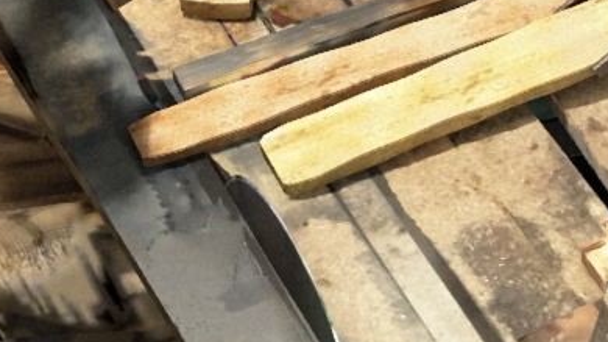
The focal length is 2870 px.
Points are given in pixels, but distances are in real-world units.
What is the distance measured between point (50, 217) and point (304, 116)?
2.558 ft

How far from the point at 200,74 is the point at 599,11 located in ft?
1.454

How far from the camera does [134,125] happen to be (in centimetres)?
311.7

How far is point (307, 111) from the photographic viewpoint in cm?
313.2

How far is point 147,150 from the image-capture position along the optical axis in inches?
121.73

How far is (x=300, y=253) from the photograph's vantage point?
2.883 metres

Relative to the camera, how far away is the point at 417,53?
3160mm

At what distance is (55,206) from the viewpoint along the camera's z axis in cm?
385.0

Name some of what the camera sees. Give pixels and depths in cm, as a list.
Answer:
- yellow wood slat (583, 39): 312.4 cm

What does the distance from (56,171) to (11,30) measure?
793mm

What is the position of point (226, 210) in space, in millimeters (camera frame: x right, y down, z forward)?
(-82, 41, 3056)

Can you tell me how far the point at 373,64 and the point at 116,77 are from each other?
28.9 centimetres

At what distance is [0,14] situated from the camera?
3277mm

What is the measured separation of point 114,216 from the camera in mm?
3061

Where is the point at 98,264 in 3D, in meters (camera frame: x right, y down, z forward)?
(-0.269, 0.123, 3.771)
